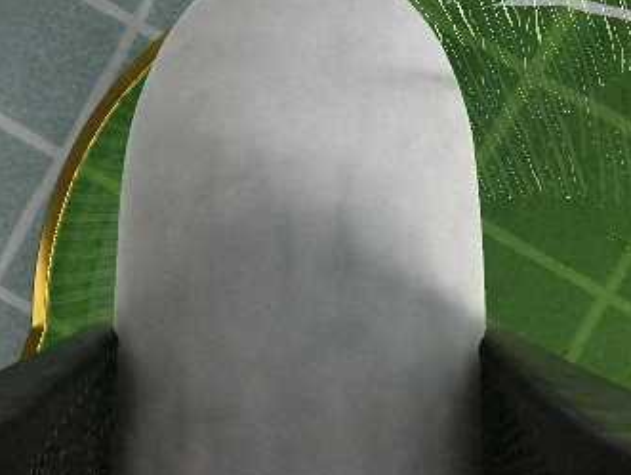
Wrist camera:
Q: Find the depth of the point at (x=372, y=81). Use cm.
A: 8.5
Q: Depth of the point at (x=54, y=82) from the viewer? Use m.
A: 0.181
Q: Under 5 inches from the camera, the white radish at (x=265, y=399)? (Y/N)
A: Y.
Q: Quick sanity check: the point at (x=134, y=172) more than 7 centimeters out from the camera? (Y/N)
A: Y.
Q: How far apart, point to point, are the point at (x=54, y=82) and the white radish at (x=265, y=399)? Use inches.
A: 5.2
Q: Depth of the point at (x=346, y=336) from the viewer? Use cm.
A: 8.2
